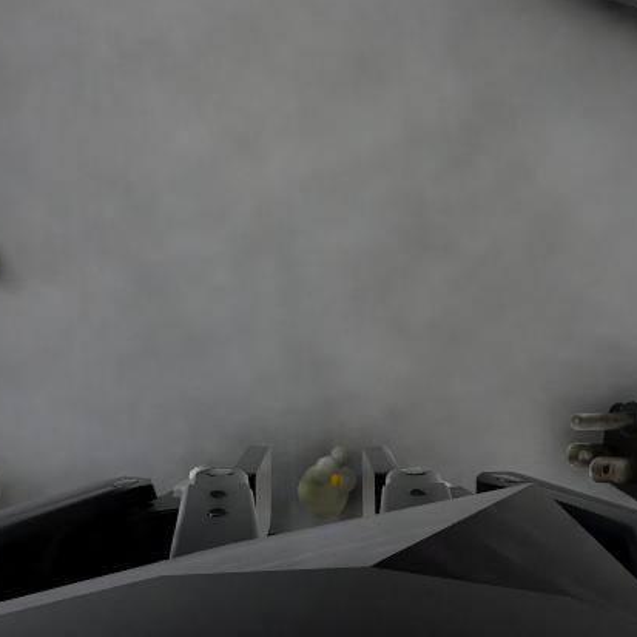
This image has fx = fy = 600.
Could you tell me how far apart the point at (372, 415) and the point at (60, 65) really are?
distance from the point at (372, 415) to the point at (60, 65) is roughly 14 centimetres
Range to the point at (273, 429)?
The camera's distance to the point at (273, 429) comes out to 19 centimetres.
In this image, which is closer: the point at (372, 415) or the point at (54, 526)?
The point at (372, 415) and the point at (54, 526) differ in depth, and the closer of them is the point at (54, 526).
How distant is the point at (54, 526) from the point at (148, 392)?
The actual distance between the point at (148, 392) and the point at (54, 526) is close to 8 centimetres.
